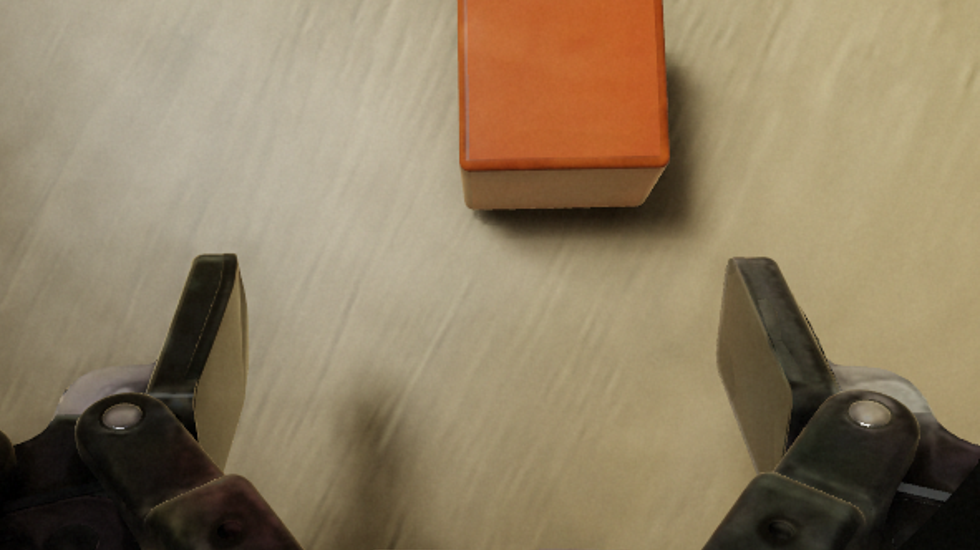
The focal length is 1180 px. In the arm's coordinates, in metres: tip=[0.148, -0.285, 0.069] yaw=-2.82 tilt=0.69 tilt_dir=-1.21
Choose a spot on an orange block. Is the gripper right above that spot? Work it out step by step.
Orange block: at (559, 70)
Spot straight below the gripper: (485, 307)
Error right in the image ≈ 0.015 m
Error up in the image ≈ 0.040 m
Image right, in the arm's axes = (cos(yaw), sin(yaw)) = (cos(-2.82), sin(-2.82)) = (-0.949, -0.316)
Image up, in the arm's axes = (-sin(yaw), cos(yaw)) = (0.316, -0.949)
Move = error right * image right + error up * image up = 0.015 * (-0.949, -0.316) + 0.040 * (0.316, -0.949) = (-0.002, -0.043) m
Target = tip + move = (0.148, -0.285) + (-0.002, -0.043) = (0.146, -0.328) m
Length of the move = sqrt((-0.002)^2 + (-0.043)^2) = 0.043 m
Lined up (within 0.02 m)? 0.043 >= 0.02, so no
